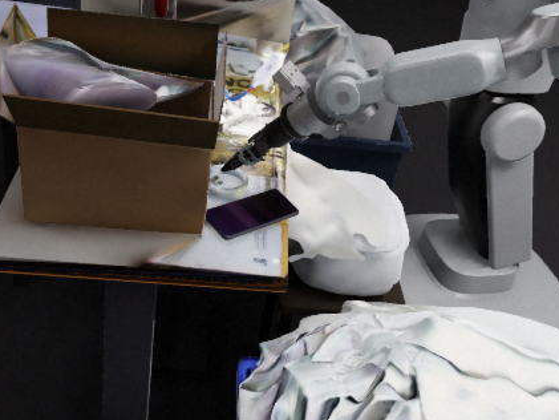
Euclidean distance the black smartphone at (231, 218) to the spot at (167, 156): 0.2 meters
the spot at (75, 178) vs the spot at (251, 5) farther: the spot at (251, 5)
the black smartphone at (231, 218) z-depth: 1.3 meters
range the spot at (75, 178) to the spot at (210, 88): 0.3 meters
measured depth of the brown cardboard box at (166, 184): 1.1 meters
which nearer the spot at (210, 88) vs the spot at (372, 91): the spot at (372, 91)
